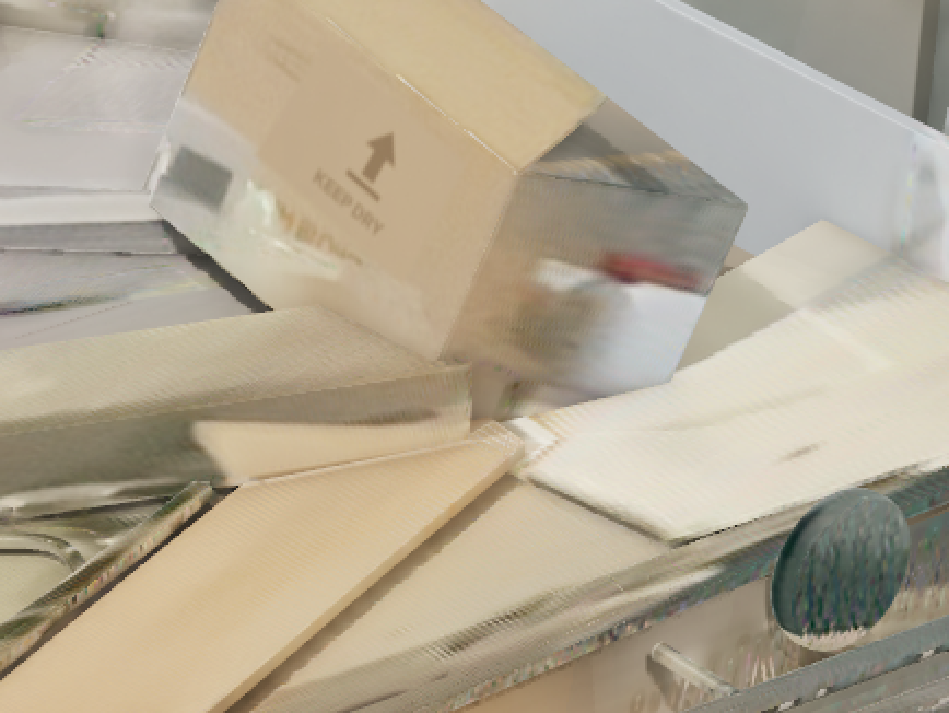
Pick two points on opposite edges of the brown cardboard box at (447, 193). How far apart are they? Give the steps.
Real size ≈ 37.0 cm
Edges: (195, 55), (692, 329)
Size in pixels = √((692 − 195)² + (329 − 55)²) = 568 px
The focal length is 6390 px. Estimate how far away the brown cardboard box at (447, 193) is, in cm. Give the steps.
Distance = focal length × real size / size in pixels = 6390 × 37.0 / 568 = 416.2 cm
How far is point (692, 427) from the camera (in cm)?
395.0
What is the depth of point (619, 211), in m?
3.896
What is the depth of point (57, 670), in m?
3.644
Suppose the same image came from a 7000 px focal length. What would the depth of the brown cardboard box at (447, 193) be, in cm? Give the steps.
Distance = focal length × real size / size in pixels = 7000 × 37.0 / 568 = 456.0 cm
